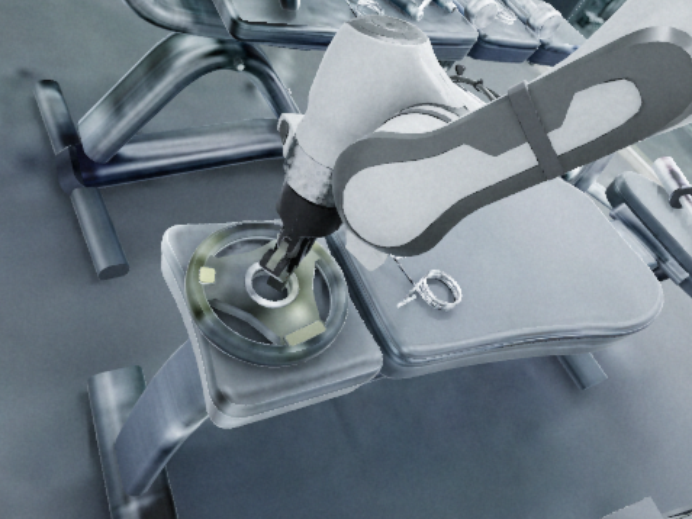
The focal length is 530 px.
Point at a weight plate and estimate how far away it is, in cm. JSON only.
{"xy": [205, 290], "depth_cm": 63.2}
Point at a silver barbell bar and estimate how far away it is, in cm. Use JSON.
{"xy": [666, 170], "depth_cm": 133.2}
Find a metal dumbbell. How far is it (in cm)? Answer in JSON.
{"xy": [485, 6], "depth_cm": 130.4}
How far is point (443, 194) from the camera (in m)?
0.365
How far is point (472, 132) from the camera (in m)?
0.345
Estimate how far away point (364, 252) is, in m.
0.511
